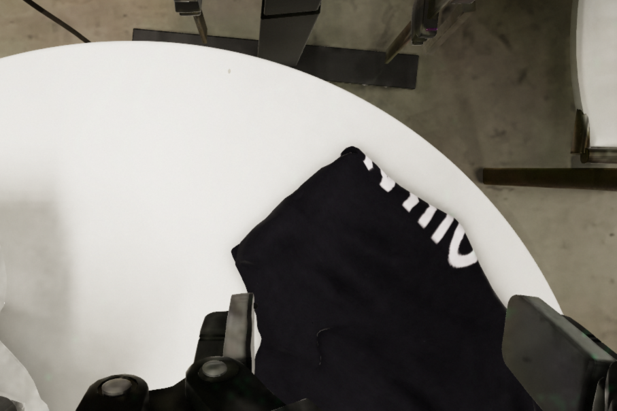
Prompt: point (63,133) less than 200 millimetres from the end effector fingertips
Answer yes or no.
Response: No

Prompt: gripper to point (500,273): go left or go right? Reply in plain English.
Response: The lateral correction needed for point (500,273) is to the right.

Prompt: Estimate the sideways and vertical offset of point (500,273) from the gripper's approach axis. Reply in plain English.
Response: The in-plane displacement from the gripper axis to point (500,273) amounts to 197 millimetres to the right and 126 millimetres down.

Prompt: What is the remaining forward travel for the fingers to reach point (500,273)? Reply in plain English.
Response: Depth-wise, along the approach, point (500,273) lies in front of the fingers by 341 millimetres.

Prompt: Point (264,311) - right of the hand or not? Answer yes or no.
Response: No

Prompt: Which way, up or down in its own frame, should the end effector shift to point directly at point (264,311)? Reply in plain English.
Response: In the gripper's own frame, the vertical direction toward point (264,311) is down.

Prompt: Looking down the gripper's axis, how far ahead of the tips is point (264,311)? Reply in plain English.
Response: In the pointing direction, the distance still to close between the jaws and point (264,311) is 314 millimetres.

